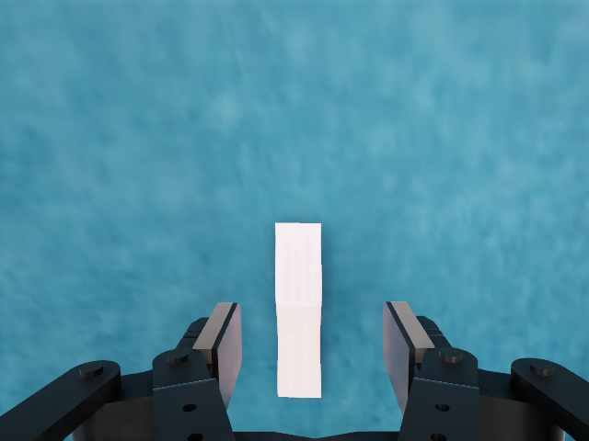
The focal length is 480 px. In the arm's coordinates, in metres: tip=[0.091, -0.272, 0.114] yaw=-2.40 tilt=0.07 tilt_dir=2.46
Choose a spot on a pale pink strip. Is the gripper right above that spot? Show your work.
Pale pink strip: at (306, 255)
Spot straight below the gripper: (310, 294)
Error right in the image ~ -0.001 m
Error up in the image ~ 0.016 m
Image right, in the arm's axes = (cos(yaw), sin(yaw)) = (cos(-2.40), sin(-2.40)) = (-0.737, -0.675)
Image up, in the arm's axes = (-sin(yaw), cos(yaw)) = (0.675, -0.737)
Move = error right * image right + error up * image up = -0.001 * (-0.737, -0.675) + 0.016 * (0.675, -0.737) = (0.012, -0.011) m
New position = tip + move = (0.091, -0.272) + (0.012, -0.011) = (0.103, -0.283) m
Distance to move = sqrt(0.012**2 + (-0.011)**2) = 0.016 m
Lined up (within 0.02 m)? 0.016 < 0.02, so yes
